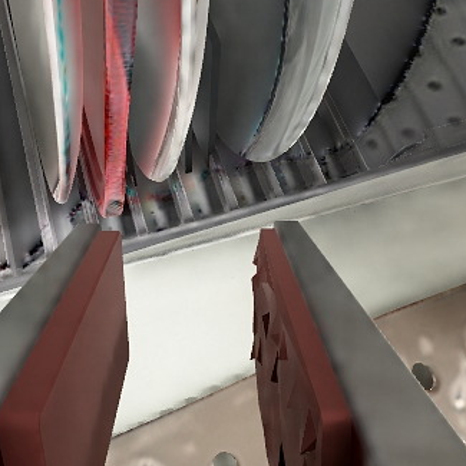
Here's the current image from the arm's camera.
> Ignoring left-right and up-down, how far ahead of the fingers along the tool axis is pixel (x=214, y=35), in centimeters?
The forward distance from the fingertips along the gripper's pointing direction to pixel (x=214, y=35) is 12.3 cm.
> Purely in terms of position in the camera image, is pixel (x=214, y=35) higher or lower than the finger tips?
In the camera image, pixel (x=214, y=35) appears higher than the finger tips.
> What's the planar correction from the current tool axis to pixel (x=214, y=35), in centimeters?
Aligning the claw with pixel (x=214, y=35) in gripper coordinates takes 0.5 cm right and 3.7 cm up.
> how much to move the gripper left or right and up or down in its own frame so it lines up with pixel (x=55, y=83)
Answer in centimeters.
Aligning the claw with pixel (x=55, y=83) in gripper coordinates takes 3.2 cm left and 2.6 cm up.
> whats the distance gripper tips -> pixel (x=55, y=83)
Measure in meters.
Straight-line range from the fingertips to pixel (x=55, y=83): 0.070 m.
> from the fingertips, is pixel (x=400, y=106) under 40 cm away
yes
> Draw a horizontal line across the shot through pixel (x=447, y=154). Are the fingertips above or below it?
In the shot, the fingertips are below pixel (x=447, y=154).
